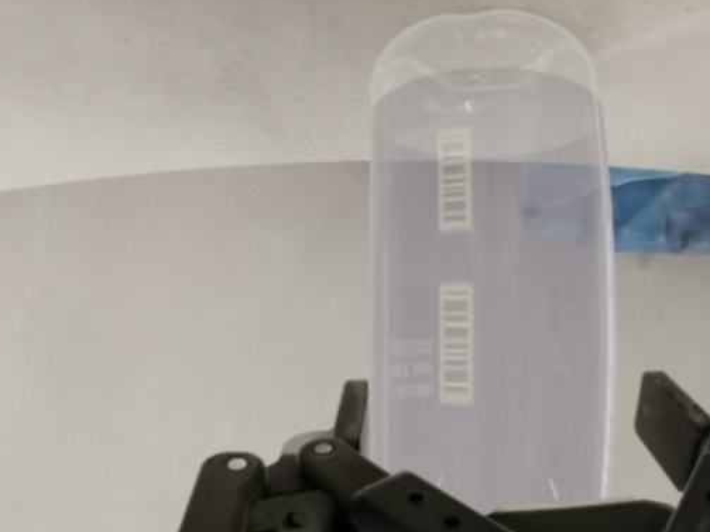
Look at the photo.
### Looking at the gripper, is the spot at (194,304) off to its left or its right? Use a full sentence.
Measured against the claw, the spot at (194,304) lies left.

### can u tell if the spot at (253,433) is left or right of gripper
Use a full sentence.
To center on the spot at (253,433), the arm must translate left.

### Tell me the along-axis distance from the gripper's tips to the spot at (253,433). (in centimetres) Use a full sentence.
The spot at (253,433) lies ahead of the gripper tips, along the gripper axis, by 30.5 centimetres.

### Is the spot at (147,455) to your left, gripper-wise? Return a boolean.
True

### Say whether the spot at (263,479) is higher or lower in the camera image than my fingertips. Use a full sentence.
In the camera image, the spot at (263,479) appears lower than the fingertips.

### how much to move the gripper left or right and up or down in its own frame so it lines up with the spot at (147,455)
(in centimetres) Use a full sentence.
The in-plane displacement from the gripper axis to the spot at (147,455) amounts to 26.4 centimetres to the left and 19.1 centimetres down.

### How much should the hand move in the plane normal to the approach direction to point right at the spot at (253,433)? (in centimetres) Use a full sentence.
The in-plane displacement from the gripper axis to the spot at (253,433) amounts to 18.1 centimetres to the left and 20.7 centimetres down.

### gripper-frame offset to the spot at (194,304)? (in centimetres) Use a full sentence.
The fingertips will meet the spot at (194,304) after a gripper-frame move of 22.8 centimetres to the left, 6.9 centimetres down and 30.9 centimetres forward.

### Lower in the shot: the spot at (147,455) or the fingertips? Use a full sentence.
In the shot, the spot at (147,455) appears lower than the fingertips.

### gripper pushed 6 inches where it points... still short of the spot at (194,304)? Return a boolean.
True

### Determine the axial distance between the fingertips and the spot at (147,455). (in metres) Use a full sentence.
Projected onto the approach axis, the distance from the fingertips to the spot at (147,455) comes to 0.228 metres.

